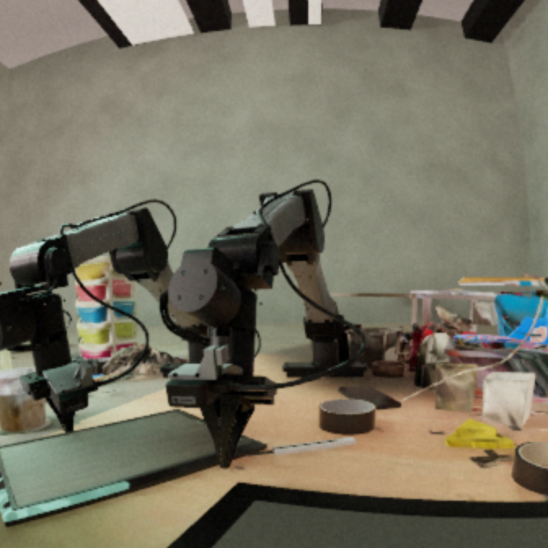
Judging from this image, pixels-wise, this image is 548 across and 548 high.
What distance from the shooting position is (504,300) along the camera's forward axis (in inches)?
40.03

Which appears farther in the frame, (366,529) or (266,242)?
(266,242)

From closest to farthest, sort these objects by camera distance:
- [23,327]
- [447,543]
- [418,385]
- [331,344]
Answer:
[447,543] < [23,327] < [418,385] < [331,344]

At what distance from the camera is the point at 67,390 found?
0.445m

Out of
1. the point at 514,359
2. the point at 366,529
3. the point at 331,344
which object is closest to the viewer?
the point at 366,529

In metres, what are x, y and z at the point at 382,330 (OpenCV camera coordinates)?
(0.307, 0.154, 1.118)

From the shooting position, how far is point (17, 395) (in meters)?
0.522

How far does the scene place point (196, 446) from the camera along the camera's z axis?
46.4cm

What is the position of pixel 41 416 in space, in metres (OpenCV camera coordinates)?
(-0.380, 0.211, 0.555)

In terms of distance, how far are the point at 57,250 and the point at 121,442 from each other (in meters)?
0.268

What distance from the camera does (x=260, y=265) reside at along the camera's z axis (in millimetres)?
478

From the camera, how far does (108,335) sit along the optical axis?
125.0 centimetres

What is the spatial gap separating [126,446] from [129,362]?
624 millimetres

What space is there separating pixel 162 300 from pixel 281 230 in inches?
9.24

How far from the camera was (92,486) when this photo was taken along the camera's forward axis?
34.1 centimetres

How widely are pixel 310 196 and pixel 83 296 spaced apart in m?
0.942

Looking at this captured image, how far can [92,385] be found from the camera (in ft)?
1.572

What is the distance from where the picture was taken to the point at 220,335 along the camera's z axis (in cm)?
45.8

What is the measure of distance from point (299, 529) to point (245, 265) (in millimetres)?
304

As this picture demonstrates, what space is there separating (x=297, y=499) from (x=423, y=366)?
562 millimetres

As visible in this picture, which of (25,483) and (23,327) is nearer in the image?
(25,483)

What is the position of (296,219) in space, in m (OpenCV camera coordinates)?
(0.035, -0.089, 0.660)
